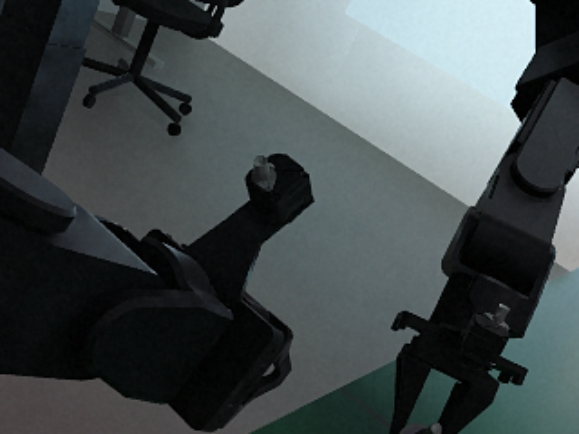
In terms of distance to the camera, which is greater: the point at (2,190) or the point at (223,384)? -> The point at (223,384)
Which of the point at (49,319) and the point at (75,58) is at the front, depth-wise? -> The point at (49,319)
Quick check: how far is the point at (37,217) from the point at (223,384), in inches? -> 6.0 in
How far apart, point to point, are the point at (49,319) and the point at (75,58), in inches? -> 19.5 in
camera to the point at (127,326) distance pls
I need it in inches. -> 13.9 in
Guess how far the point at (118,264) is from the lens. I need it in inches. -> 13.4 in
